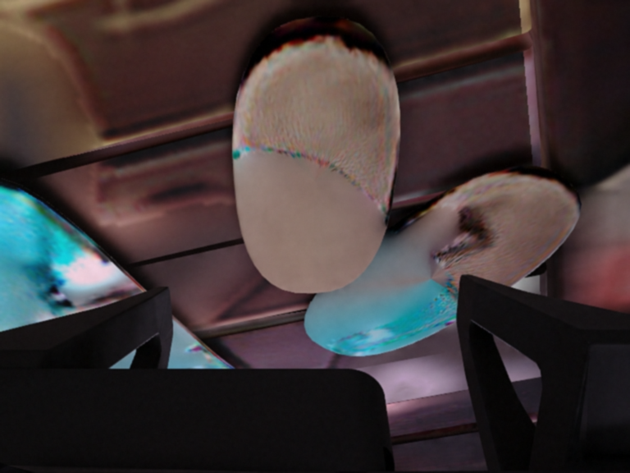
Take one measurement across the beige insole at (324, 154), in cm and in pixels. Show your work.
Real size ≈ 5.8 cm
Opposite edges: (232, 154), (398, 154)
Apparent size = 398 − 232 = 166 px
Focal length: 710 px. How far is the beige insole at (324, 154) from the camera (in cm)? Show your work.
Depth = focal length × real size / apparent size = 710 × 5.8 / 166 = 24.8 cm
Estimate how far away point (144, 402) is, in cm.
10.1
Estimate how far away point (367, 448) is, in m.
0.090
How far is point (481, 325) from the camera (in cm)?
16.1
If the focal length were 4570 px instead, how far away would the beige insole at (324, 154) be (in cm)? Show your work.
Depth = focal length × real size / apparent size = 4570 × 5.8 / 166 = 159.7 cm
